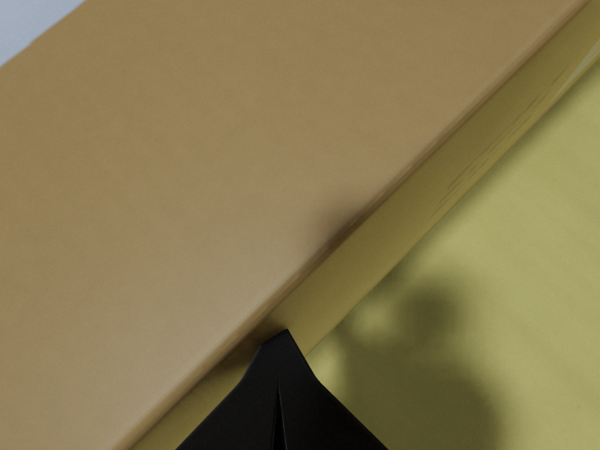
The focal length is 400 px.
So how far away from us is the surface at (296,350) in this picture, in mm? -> 93 millimeters.
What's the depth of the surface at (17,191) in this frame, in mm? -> 94 millimeters.
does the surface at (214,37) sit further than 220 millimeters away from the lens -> No.
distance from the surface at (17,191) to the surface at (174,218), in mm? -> 40 millimeters.
